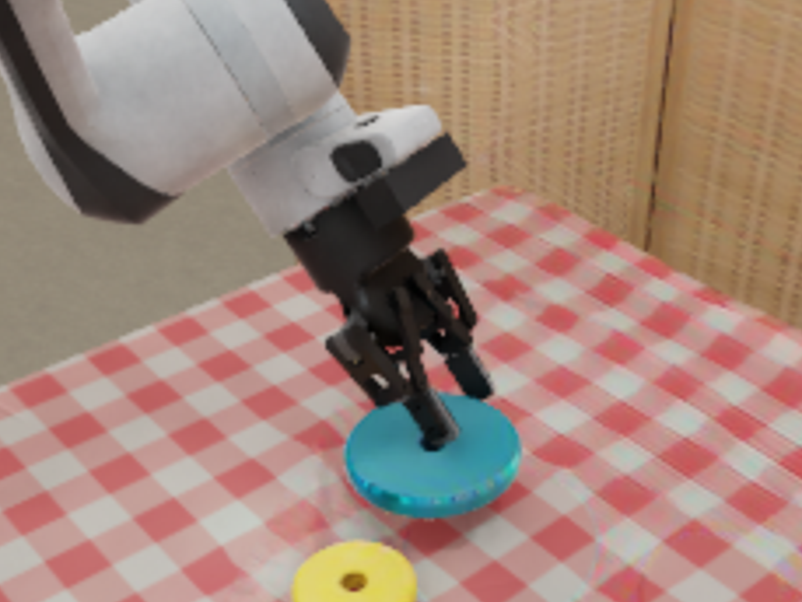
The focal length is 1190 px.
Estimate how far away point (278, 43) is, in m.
0.625
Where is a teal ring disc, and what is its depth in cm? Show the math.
Position in the image: (401, 449)
Opposite edges: (344, 455), (520, 455)
Size in pixels = 520 - 344 = 176 px
Real size ~ 11.6 cm
Distance from the camera = focal length * real size / size in pixels = 1190 * 11.6 / 176 = 78.4 cm
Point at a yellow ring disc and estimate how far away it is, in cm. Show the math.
Position in the image: (330, 568)
Opposite edges: (290, 591), (415, 591)
Size in pixels = 415 - 290 = 125 px
Real size ~ 7.7 cm
Distance from the camera = focal length * real size / size in pixels = 1190 * 7.7 / 125 = 73.3 cm
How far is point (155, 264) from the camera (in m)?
2.410
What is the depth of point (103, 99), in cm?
60.0
